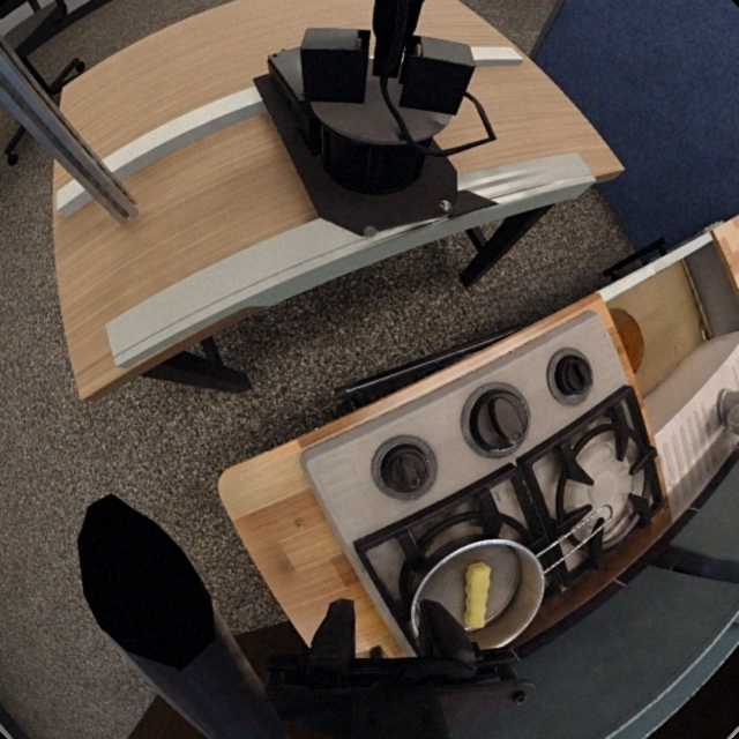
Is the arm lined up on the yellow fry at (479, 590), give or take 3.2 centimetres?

No

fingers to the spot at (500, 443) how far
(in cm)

Close to 14.8 centimetres.

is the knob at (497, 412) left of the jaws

No

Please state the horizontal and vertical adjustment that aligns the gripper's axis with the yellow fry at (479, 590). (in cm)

The gripper should go 6.9 centimetres right and 2.6 centimetres down.

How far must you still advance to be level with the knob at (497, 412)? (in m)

The knob at (497, 412) is 0.081 metres ahead.

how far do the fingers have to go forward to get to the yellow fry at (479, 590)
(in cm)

The yellow fry at (479, 590) is 6.7 centimetres ahead.

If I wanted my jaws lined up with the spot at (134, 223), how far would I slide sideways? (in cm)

Just about 23.6 centimetres left.

